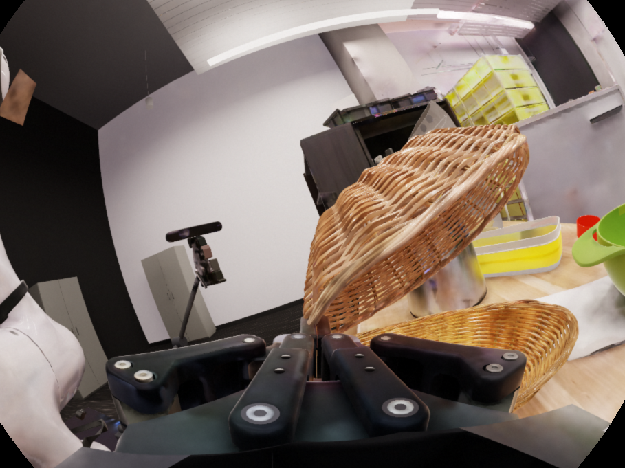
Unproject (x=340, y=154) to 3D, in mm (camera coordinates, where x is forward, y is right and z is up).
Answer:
(1665, 192, 547)

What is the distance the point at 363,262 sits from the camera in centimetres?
9.2

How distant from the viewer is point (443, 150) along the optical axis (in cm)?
10.7

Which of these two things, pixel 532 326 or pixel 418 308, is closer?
pixel 532 326

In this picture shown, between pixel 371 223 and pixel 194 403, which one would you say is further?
pixel 371 223

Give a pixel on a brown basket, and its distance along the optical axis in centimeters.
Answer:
(388, 227), 9.8 centimeters

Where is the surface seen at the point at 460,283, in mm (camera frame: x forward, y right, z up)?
(337, 230, -78)

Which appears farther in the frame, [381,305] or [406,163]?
[381,305]

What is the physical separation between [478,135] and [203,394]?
0.562 feet

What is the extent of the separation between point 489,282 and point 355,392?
0.480m

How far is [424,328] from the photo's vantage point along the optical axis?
10.47 inches

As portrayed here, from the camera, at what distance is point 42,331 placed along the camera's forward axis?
0.454ft

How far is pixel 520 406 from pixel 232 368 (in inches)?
7.41

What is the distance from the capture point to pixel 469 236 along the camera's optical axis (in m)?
0.222

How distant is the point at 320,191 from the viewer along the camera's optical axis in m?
1.660

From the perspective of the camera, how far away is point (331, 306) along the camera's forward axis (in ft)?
0.602

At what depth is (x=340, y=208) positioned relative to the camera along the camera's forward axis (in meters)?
0.132

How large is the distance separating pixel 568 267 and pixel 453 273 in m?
0.227
